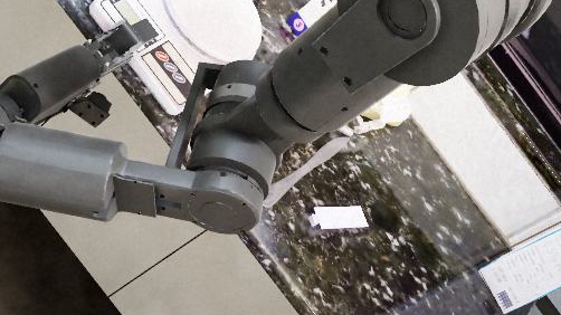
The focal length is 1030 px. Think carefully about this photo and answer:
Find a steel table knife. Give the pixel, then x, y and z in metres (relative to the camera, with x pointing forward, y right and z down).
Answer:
[330,151], at (1.341, 0.065, -0.008)

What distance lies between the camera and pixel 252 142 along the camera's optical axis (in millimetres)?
822

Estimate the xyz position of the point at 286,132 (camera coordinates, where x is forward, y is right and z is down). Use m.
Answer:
(0.771, 0.005, -0.019)

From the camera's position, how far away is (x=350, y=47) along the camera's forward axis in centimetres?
55.4

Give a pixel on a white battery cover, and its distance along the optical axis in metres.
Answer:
(333, 216), 1.275 metres

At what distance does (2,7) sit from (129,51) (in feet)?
2.805

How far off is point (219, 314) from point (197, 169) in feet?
3.574

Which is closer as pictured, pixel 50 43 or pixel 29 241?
pixel 50 43

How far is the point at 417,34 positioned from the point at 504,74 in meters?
0.974

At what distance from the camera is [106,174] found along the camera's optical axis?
79.8cm

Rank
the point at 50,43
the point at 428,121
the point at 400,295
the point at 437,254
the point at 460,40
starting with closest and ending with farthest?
the point at 460,40, the point at 400,295, the point at 437,254, the point at 428,121, the point at 50,43

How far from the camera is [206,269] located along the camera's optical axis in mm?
1850

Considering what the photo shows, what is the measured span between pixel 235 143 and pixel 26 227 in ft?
4.071

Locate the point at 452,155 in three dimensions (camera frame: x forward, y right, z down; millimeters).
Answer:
(1504, 251, -2)

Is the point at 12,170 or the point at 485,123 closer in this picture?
the point at 12,170

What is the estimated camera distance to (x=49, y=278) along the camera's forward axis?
1.946 meters

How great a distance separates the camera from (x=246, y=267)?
1.799 m

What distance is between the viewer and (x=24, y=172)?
80.3cm

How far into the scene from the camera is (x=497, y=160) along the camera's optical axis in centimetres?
147.0
